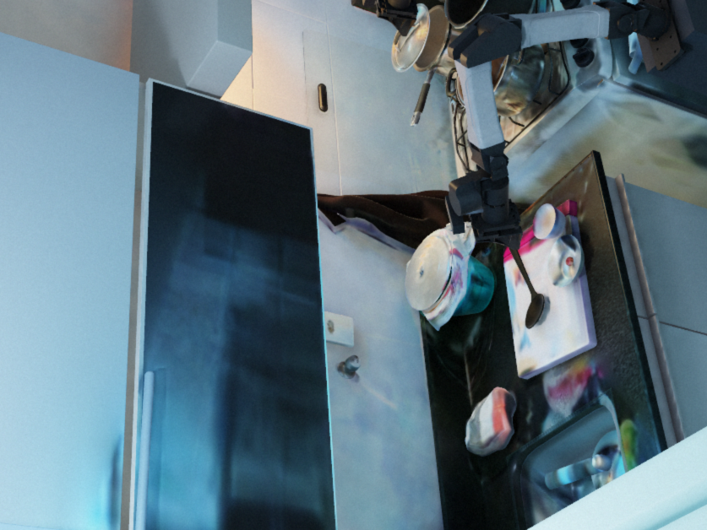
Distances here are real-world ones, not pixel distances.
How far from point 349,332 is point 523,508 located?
55.2cm

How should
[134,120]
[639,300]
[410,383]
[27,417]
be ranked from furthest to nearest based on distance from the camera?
[410,383] → [639,300] → [134,120] → [27,417]

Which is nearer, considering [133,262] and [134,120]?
[134,120]

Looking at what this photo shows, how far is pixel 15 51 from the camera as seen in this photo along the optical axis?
224.8 centimetres

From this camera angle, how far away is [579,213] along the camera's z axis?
2640 millimetres

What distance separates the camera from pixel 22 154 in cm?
213.7

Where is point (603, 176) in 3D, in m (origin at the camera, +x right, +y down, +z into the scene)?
(0.542, -0.191, 2.618)

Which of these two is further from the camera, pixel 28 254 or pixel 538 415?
pixel 538 415

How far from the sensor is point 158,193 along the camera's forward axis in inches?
88.51

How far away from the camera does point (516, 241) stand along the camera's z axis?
8.495 ft

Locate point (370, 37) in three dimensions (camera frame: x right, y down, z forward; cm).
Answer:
(4.8, -64.2, 339.2)

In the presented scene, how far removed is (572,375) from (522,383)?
172mm

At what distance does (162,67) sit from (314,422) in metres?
0.916

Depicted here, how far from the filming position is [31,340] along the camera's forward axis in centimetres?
195.9

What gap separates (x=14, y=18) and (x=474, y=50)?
112.7 cm

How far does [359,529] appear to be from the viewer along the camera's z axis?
253.2 centimetres

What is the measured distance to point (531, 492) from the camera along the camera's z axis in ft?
8.685
